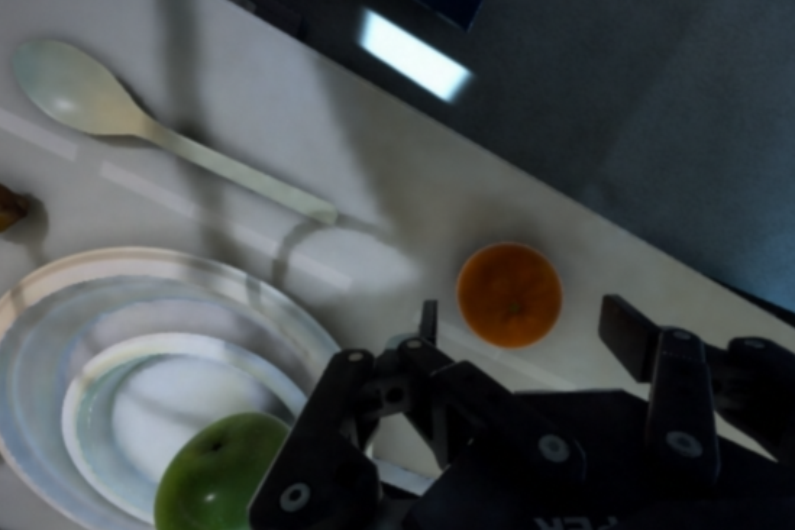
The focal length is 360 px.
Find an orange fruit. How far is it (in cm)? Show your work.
Position in the image: (510, 293)
Endpoints: (509, 241), (509, 348)
Size in the image = 348 - 241 = 107 px
Actual size ~ 5.1 cm
Distance = focal length * actual size / size in the image = 360 * 5.1 / 107 = 17.2 cm
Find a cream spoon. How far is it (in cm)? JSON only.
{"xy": [48, 77], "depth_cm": 16.3}
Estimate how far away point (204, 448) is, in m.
0.18
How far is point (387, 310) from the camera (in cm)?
20.7
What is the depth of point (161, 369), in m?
0.21
